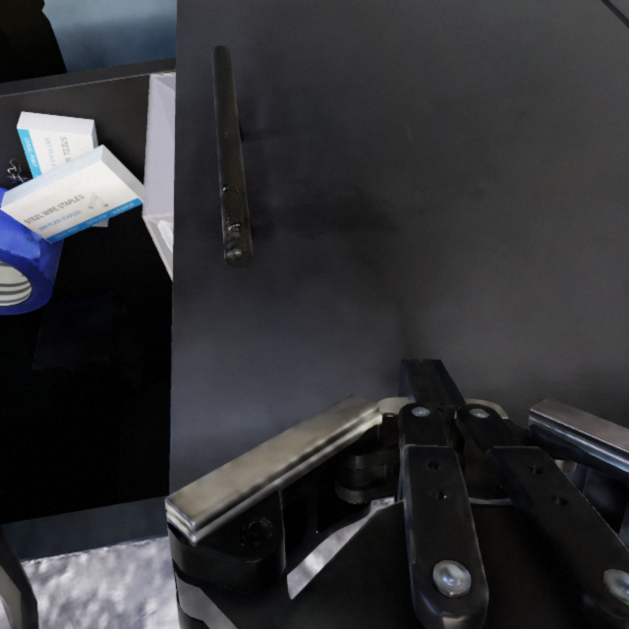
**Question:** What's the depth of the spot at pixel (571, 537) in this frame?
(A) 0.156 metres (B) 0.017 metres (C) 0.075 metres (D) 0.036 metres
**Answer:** C

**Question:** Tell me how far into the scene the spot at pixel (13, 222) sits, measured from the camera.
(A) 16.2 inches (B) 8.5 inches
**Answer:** A

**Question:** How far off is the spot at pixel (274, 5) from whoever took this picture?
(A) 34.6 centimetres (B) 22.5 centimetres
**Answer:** A

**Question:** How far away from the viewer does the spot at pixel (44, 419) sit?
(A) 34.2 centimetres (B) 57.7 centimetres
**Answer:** B

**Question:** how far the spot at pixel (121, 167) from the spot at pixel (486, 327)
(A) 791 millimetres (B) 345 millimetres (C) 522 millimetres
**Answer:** B

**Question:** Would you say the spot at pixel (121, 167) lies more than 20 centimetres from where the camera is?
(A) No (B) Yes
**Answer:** B

